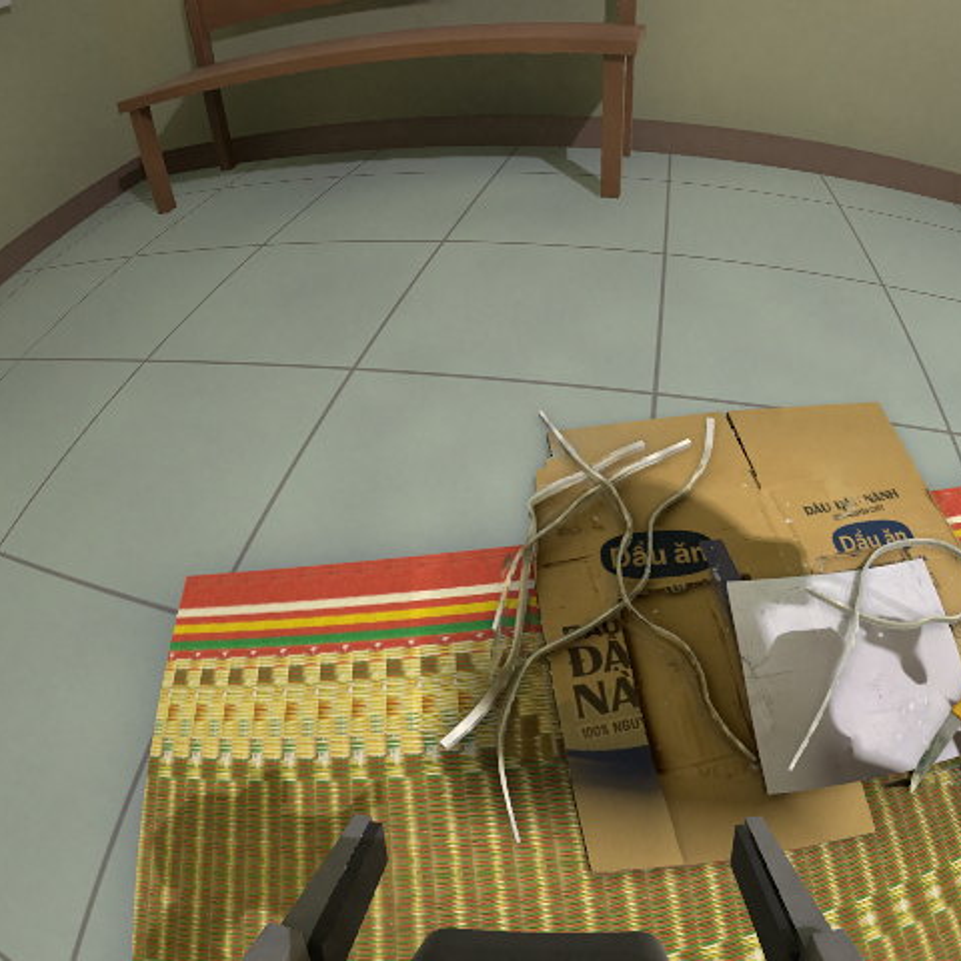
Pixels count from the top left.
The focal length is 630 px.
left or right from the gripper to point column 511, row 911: left
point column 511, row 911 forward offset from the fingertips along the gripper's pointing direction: 315 mm
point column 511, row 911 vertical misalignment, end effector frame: down by 315 mm
